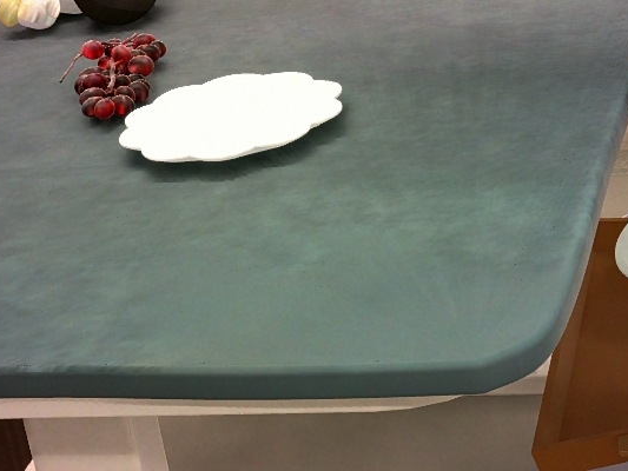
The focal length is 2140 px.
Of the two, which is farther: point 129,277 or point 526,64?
point 526,64

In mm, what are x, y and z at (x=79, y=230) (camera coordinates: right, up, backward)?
(-165, 4, -1507)

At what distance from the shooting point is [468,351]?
4.085 ft

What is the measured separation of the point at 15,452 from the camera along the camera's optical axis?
2.491m

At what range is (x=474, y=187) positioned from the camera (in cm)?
146.1

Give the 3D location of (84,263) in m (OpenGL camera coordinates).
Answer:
(-0.156, -0.019, -1.453)

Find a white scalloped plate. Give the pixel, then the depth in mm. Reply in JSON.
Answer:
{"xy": [225, 115], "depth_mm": 1658}

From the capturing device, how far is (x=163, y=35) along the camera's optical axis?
187.7 centimetres

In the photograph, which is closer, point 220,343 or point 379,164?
point 220,343

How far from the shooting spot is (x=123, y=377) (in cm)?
129.9

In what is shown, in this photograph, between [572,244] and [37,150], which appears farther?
[37,150]

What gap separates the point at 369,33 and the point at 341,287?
19.12 inches

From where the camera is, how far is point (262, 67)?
175.8 centimetres

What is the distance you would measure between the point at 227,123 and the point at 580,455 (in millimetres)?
393

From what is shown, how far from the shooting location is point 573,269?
52.12 inches

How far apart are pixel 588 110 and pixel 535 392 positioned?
1.139 meters

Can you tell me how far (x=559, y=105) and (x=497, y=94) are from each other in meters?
0.059

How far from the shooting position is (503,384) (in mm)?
1243
